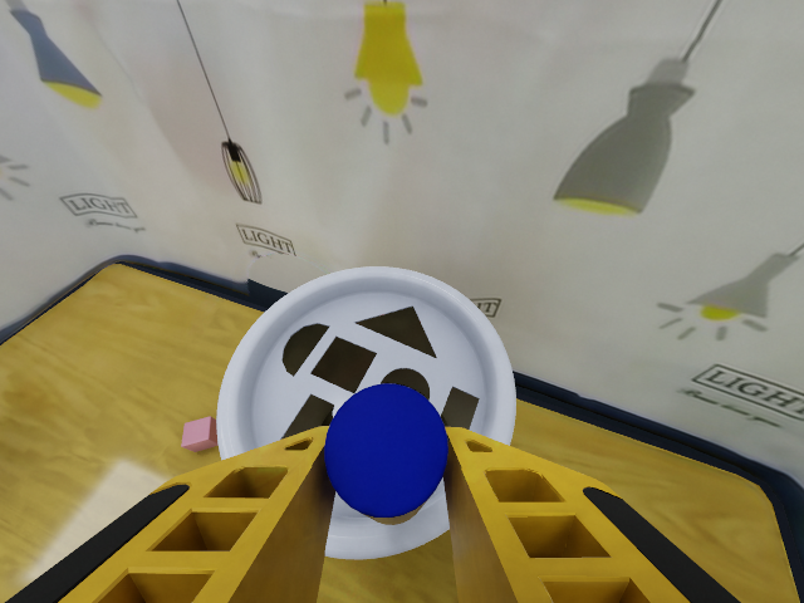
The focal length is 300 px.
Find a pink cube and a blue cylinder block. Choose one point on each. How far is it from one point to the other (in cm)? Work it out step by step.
Pink cube: pixel (196, 439), depth ≈ 34.3 cm
Blue cylinder block: pixel (363, 441), depth ≈ 6.9 cm
Difference in the image plane ≈ 25.7 cm
Depth difference = 34.3 − 6.9 = 27.4 cm
Distance = √(difference in the image plane² + depth difference²) = √(25.7² + 27.4²) = 37.6 cm
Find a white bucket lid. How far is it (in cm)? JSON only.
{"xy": [469, 342], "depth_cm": 21.7}
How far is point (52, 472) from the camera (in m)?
0.349
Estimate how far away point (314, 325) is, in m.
0.263
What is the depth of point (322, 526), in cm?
7.0
